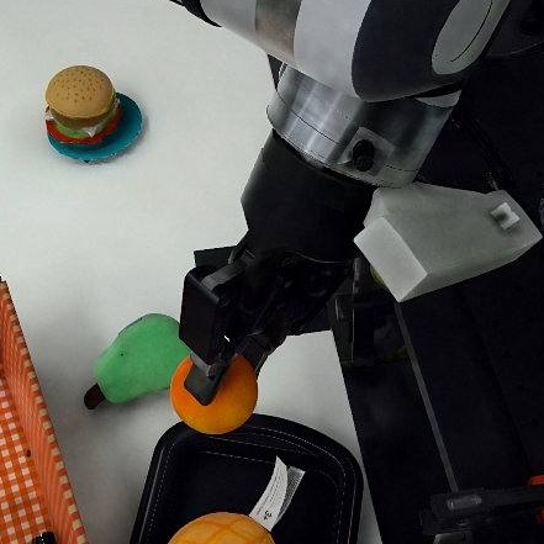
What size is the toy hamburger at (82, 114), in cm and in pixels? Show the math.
Physical span ≈ 8.0 cm
Edge pixels: (82, 65), (82, 145)
Span in pixels = 145 - 65 = 80 px
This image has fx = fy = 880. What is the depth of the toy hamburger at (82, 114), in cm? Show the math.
Depth = focal length * physical span / span in pixels = 880 * 8.0 / 80 = 88.0 cm
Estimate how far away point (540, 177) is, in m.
0.68
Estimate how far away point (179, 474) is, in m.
0.67
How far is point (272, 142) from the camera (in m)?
0.47
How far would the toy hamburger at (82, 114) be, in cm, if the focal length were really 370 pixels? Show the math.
Depth = focal length * physical span / span in pixels = 370 * 8.0 / 80 = 37.0 cm
